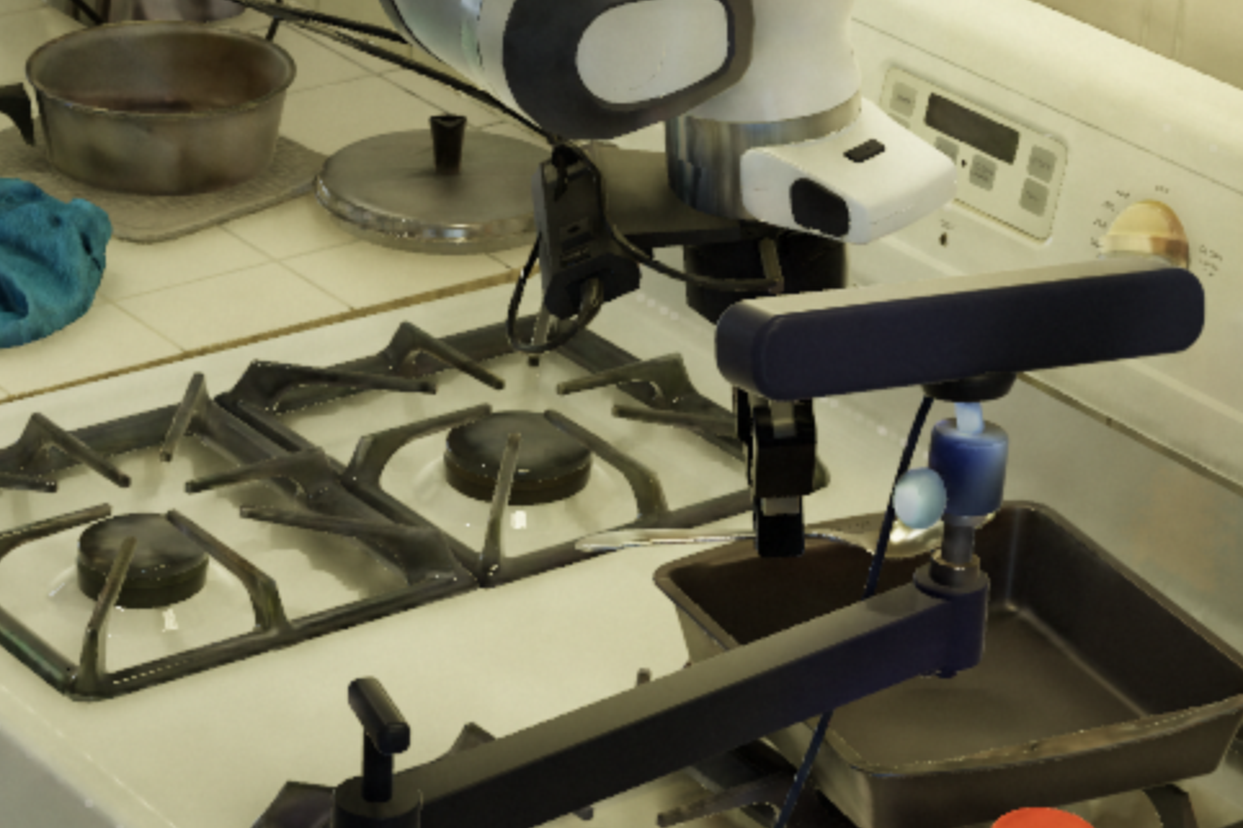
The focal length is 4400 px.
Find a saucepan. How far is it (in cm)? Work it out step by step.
Position in the image: (179, 88)
Endpoints: (38, 108), (283, 108)
Apparent size = 283 - 38 = 245 px
True size ≈ 14.7 cm
Distance = focal length * true size / apparent size = 4400 * 14.7 / 245 = 264.0 cm
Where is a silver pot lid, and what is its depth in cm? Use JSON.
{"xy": [421, 207], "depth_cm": 258.8}
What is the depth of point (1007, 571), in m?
2.141
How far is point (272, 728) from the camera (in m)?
2.068
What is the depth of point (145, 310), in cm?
249.6
